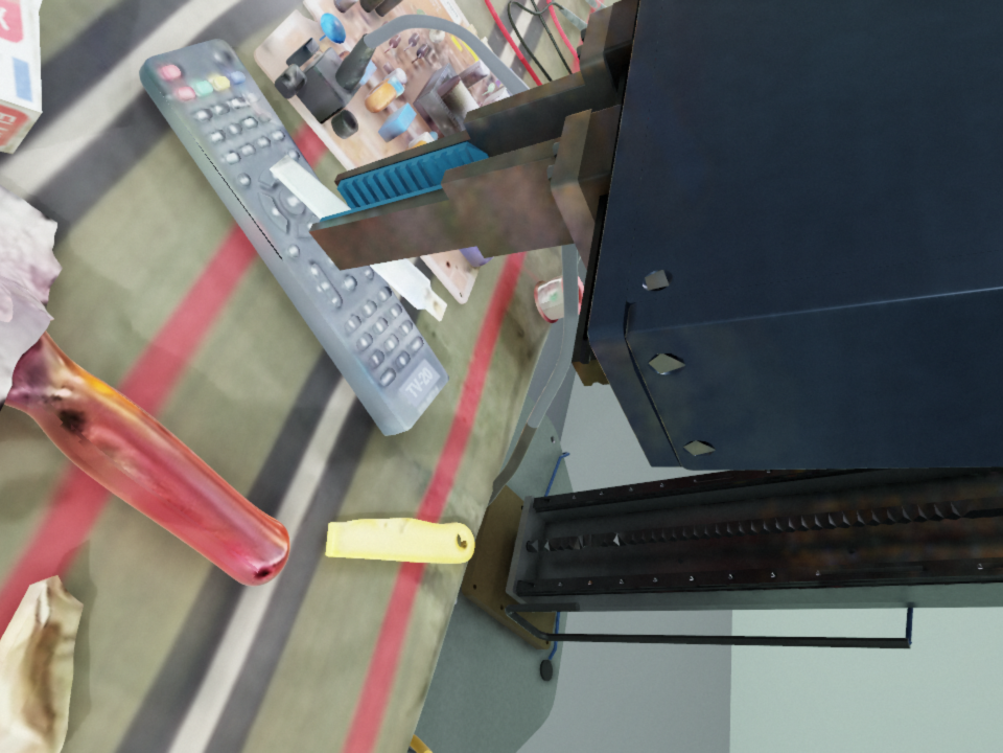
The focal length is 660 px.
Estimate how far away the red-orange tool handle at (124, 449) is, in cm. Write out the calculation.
Physical size: about 9.7 cm
Edge pixels: (16, 362), (279, 573)
Apparent size = sqrt((279 - 16)^2 + (573 - 362)^2) = 337 px
Distance = focal length * physical size / apparent size = 660 * 9.7 / 337 = 19.0 cm
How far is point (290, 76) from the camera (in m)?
0.287
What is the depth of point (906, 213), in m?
0.090
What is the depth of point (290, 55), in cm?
30.1
